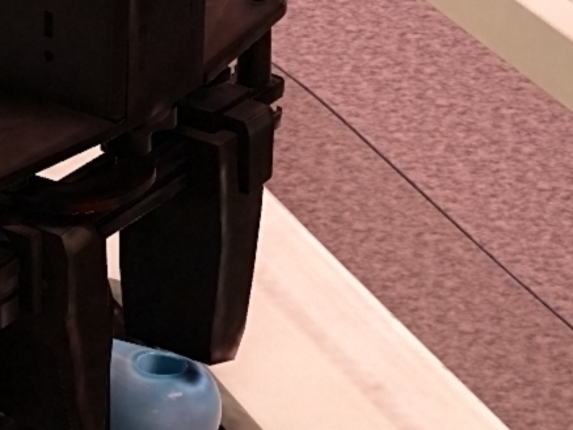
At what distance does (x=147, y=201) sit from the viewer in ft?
1.521

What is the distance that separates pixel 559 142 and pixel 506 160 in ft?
0.182

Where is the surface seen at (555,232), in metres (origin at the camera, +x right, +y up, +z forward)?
(0.200, -0.013, 1.897)

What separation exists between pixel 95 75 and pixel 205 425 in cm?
7.2

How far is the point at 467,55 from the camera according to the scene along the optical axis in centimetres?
216.8

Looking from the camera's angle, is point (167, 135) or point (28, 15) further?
point (167, 135)

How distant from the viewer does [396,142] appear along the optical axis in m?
2.022

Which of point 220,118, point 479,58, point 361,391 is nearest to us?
point 220,118

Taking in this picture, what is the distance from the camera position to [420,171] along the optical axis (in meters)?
1.979

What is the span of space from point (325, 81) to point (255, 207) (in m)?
1.636

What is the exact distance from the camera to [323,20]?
7.304 feet

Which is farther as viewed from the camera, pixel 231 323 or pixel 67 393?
pixel 231 323

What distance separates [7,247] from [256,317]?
10.7 cm

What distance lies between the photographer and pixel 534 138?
203.3cm

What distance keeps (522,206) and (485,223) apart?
0.134 ft

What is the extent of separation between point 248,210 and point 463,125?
1.577 metres

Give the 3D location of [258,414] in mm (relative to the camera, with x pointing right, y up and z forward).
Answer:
(-5, -39, 498)

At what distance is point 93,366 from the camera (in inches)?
17.64

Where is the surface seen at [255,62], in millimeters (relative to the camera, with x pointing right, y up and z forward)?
(-6, 29, 489)

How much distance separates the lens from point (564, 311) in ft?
5.891

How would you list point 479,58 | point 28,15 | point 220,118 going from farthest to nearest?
1. point 479,58
2. point 220,118
3. point 28,15

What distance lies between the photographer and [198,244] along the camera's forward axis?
48.0 centimetres

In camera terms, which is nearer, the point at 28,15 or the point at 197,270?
the point at 28,15
